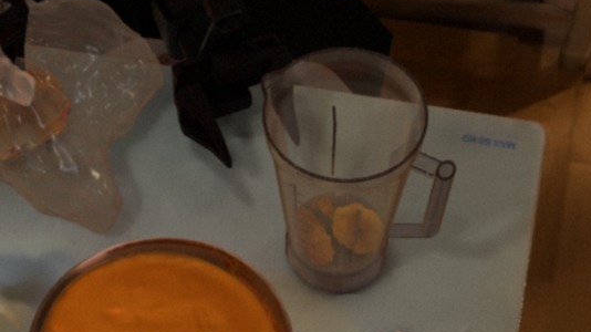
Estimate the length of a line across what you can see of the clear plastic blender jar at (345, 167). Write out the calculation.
Actual span ~ 12.4 cm
Endpoints: (276, 180), (425, 154)
Span in pixels = sqrt((425 - 276)**2 + (180 - 154)**2) = 151 px
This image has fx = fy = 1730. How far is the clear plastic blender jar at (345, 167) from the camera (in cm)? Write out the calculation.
Depth = focal length * actual span / span in pixels = 1730 * 12.4 / 151 = 142.1 cm
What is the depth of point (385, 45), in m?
2.430
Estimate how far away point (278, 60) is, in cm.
156.9
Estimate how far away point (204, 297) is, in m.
1.386
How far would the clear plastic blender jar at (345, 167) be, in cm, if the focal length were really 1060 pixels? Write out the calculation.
Depth = focal length * actual span / span in pixels = 1060 * 12.4 / 151 = 87.0 cm
